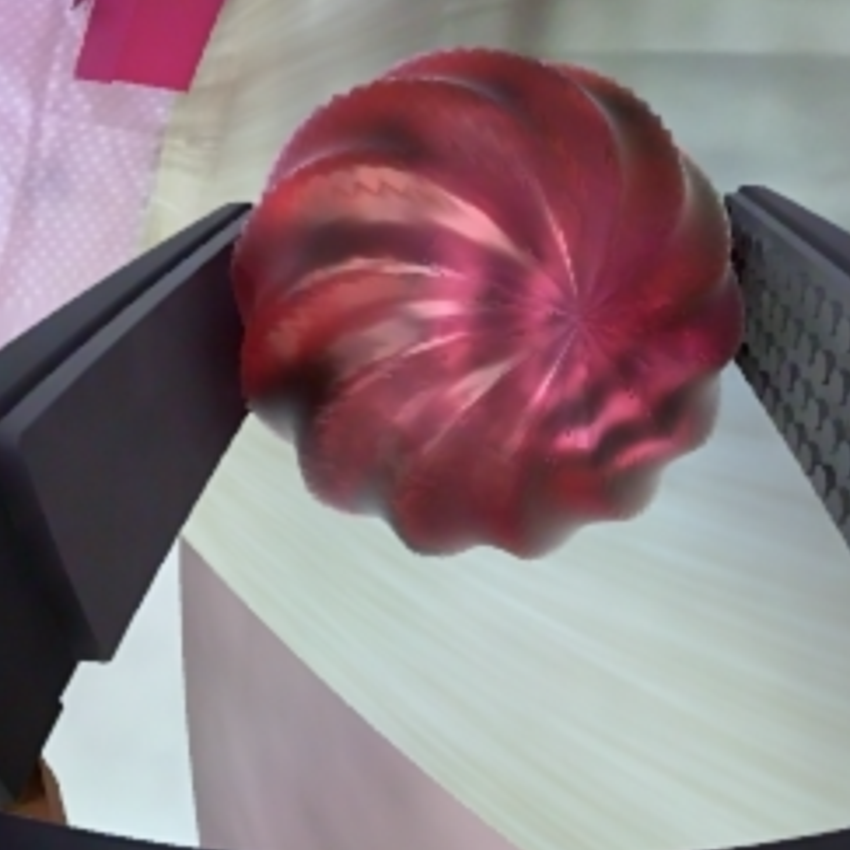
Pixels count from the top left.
Edge to edge, the red ornament ball @ (491, 365) spans 49 mm.
Along the camera's viewing axis, the red ornament ball @ (491, 365) is 65 mm out.
